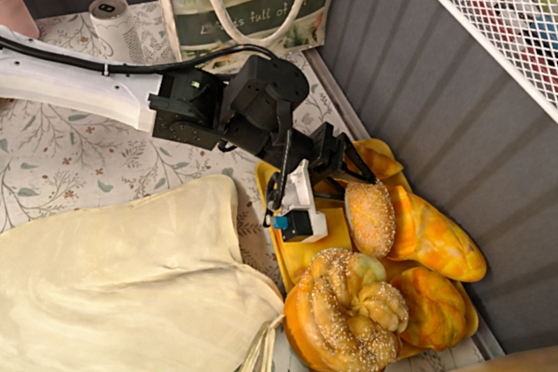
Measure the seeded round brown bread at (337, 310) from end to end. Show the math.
Actual size: about 13.1 cm
Edge pixels: (285, 299), (406, 326)
Apparent size = sqrt((406 - 285)^2 + (326 - 299)^2) = 124 px
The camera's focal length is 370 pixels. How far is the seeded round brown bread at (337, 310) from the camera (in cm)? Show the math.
Distance from the camera = focal length * actual size / apparent size = 370 * 13.1 / 124 = 39.1 cm
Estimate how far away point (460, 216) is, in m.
0.483
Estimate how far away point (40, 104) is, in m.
0.609
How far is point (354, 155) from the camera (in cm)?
47.5
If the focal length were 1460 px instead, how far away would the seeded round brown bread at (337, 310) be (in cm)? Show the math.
Distance from the camera = focal length * actual size / apparent size = 1460 * 13.1 / 124 = 154.2 cm
